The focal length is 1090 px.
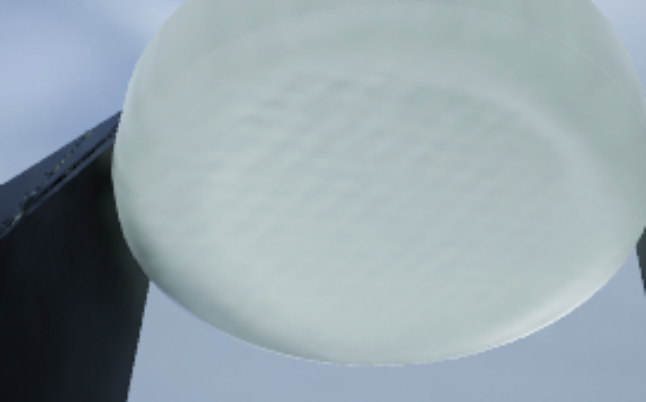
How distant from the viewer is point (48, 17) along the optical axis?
22.2 cm

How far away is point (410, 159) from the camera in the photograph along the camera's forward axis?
0.123 metres

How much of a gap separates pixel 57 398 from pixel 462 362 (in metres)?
0.146

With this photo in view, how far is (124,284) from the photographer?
13.8 centimetres

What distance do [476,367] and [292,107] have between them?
14.7 centimetres

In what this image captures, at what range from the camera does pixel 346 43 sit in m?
0.108

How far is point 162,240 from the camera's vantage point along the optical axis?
13.1 cm

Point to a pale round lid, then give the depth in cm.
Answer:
(446, 117), 11.8 cm

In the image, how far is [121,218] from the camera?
130mm

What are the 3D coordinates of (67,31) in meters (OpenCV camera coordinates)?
(-0.052, -0.035, 0.225)

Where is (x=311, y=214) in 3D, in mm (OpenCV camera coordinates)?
(-1, 1, 130)

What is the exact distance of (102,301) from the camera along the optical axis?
13.0 centimetres

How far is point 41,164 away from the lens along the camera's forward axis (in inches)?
4.80
